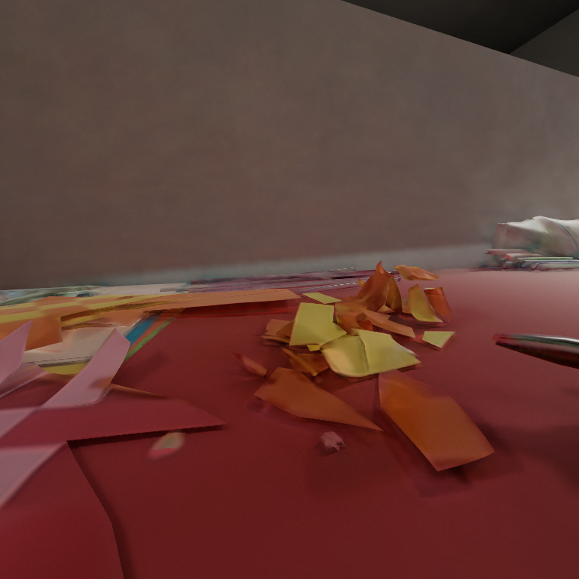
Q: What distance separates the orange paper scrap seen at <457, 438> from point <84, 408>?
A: about 101 millimetres
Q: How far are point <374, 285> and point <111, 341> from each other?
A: about 146 millimetres
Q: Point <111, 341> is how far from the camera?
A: about 100 millimetres
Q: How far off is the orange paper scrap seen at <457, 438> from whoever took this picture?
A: about 54 millimetres
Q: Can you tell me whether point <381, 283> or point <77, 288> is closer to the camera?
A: point <381, 283>
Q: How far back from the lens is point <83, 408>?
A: about 70 millimetres
